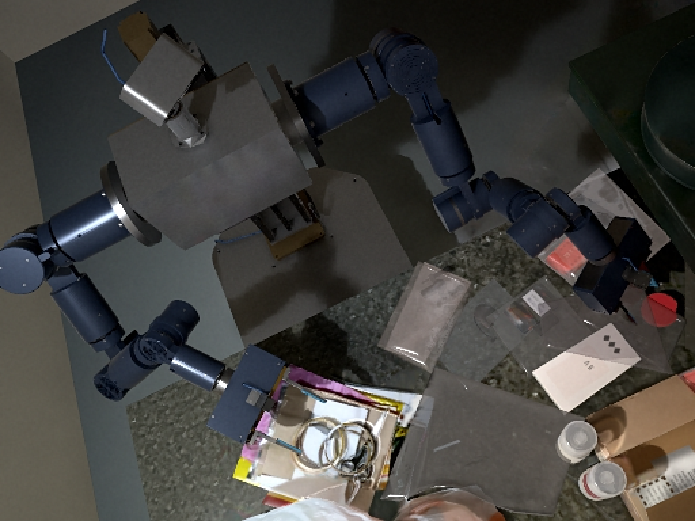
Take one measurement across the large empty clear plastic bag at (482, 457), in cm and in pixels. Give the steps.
Physical size: about 28.6 cm
Edges: (407, 432), (563, 484)
Apparent size = sqrt((563 - 407)^2 + (484 - 432)^2) = 164 px
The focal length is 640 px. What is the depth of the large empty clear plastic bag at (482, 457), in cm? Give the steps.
Depth = focal length * physical size / apparent size = 640 * 28.6 / 164 = 111.6 cm
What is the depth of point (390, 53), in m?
1.140
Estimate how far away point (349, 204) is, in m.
1.922
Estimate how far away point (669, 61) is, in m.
1.033
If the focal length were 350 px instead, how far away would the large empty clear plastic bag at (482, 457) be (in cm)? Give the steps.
Depth = focal length * physical size / apparent size = 350 * 28.6 / 164 = 61.0 cm
